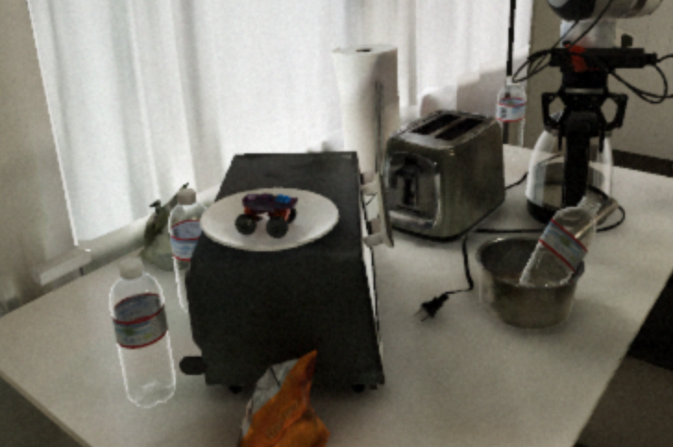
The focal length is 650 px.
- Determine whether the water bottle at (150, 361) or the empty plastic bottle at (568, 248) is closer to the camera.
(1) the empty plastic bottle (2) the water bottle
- (2)
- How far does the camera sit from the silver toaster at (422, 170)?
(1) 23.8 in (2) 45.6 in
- (2)
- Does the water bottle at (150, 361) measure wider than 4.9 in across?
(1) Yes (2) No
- (2)
